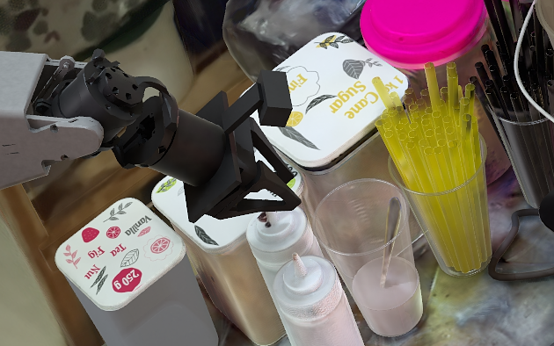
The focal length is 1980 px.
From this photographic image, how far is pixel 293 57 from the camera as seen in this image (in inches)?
77.47

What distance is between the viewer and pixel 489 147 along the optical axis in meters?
2.026

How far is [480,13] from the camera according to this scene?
192.7cm

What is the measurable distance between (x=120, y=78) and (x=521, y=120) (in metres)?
0.457

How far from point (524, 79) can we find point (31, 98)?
0.532m

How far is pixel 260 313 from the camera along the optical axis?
195.5 centimetres

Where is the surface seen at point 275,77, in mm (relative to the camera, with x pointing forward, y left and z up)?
(1671, 1, 81)

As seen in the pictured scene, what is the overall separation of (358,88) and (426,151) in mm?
126

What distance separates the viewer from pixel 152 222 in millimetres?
1922

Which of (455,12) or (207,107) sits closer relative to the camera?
(207,107)

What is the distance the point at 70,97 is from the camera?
1628 millimetres

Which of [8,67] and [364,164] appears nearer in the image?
[8,67]

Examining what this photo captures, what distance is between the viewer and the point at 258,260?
6.029ft

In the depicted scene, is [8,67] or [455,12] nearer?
[8,67]

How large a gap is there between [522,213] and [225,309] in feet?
1.044

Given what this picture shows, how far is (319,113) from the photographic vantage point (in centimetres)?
190.5

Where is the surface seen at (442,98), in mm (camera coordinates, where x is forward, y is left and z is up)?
(1870, -157, 70)
